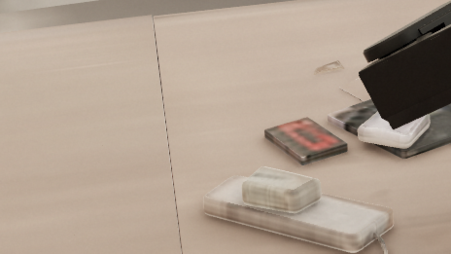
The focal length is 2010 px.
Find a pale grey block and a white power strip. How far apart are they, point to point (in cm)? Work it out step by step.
Pale grey block: at (281, 184), depth ≈ 269.5 cm
White power strip: at (340, 221), depth ≈ 266.7 cm
Difference across the image ≈ 9.3 cm
Depth difference = 269.5 − 266.7 = 2.8 cm
Total distance = √(difference across the image² + depth difference²) = √(9.3² + 2.8²) = 9.7 cm
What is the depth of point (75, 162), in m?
2.922
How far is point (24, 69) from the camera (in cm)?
324.4
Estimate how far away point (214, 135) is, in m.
2.991
